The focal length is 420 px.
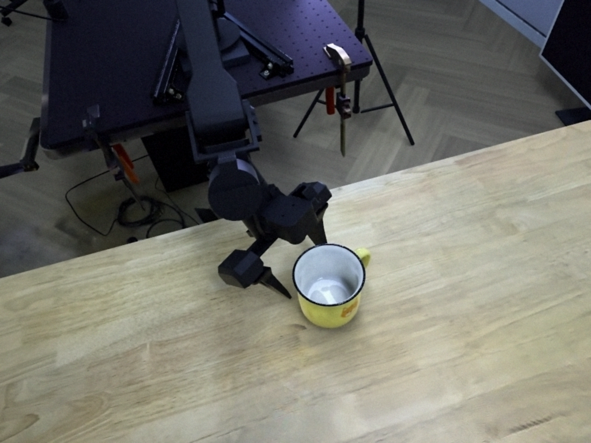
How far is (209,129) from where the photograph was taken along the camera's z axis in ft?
1.618

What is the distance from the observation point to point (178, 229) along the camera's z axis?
1618mm

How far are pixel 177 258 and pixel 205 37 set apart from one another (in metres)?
0.352

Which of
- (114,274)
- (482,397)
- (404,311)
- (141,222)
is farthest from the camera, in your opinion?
(141,222)

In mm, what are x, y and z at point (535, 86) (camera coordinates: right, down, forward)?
(1120, -628, 1978)

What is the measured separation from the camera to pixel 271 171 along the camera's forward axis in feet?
5.807

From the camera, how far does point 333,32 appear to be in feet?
3.094

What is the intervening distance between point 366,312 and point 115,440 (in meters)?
0.368

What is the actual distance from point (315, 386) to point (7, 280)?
0.530 m

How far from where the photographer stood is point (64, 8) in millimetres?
1053

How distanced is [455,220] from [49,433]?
661mm

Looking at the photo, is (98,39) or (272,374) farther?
(98,39)

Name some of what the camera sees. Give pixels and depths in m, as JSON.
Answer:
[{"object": "yellow mug", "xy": [320, 271], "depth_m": 0.632}]

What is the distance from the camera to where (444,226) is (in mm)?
697

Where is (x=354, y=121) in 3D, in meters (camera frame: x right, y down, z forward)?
(0.268, -0.453, 1.922)

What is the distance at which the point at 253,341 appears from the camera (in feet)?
1.971

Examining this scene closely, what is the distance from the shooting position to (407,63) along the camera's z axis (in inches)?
85.16

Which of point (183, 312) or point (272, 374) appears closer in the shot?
point (272, 374)
